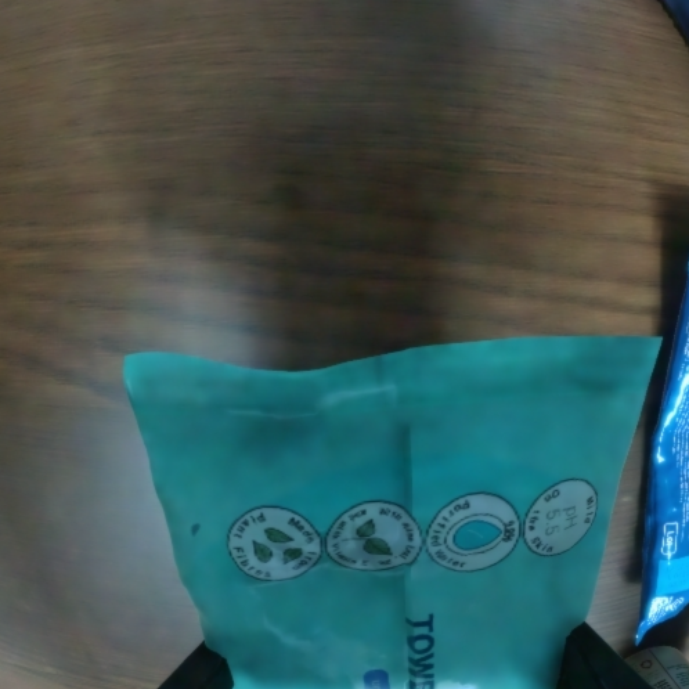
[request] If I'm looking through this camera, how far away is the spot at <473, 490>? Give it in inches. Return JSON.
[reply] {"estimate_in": 2.9}
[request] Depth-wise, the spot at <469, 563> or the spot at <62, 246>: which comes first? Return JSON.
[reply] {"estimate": "spot at <469, 563>"}
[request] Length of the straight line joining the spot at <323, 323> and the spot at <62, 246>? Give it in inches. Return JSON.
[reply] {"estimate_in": 4.1}
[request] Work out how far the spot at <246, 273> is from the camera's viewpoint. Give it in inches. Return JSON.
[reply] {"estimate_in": 6.9}
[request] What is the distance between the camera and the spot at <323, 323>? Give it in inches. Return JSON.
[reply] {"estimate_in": 7.1}
